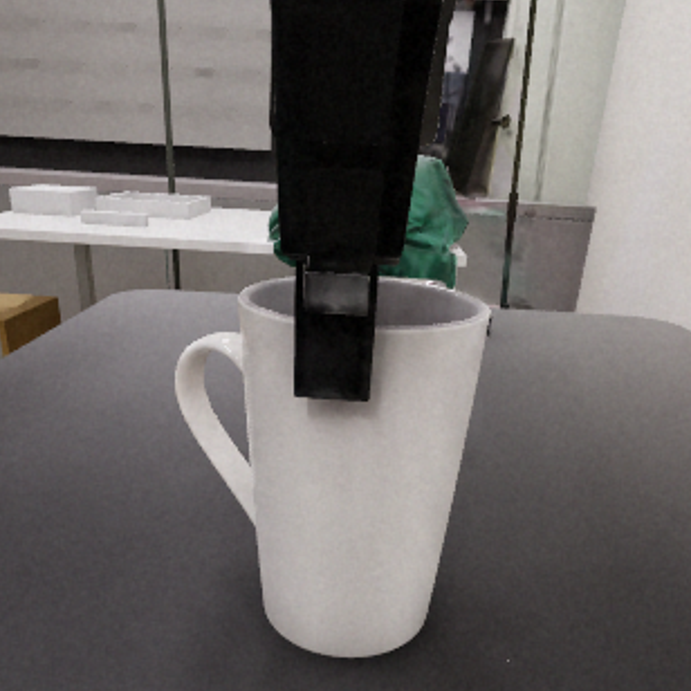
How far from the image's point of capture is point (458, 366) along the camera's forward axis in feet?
0.675

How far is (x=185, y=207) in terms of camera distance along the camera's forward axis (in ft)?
6.272

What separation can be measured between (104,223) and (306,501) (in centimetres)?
162.9

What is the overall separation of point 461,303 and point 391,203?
0.114m

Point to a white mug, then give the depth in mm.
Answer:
[382, 503], 208 mm

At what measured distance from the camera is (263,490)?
0.225m

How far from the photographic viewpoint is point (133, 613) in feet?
0.816

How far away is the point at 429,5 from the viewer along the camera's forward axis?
111 millimetres

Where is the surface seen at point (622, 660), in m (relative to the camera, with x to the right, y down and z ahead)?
(0.108, 0.123, 0.236)

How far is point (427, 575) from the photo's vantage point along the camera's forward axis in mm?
234

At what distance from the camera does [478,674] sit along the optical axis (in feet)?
0.738

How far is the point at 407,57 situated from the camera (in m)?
0.117

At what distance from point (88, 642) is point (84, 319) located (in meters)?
0.515

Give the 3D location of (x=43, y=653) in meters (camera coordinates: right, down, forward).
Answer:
(-0.111, 0.115, 0.224)
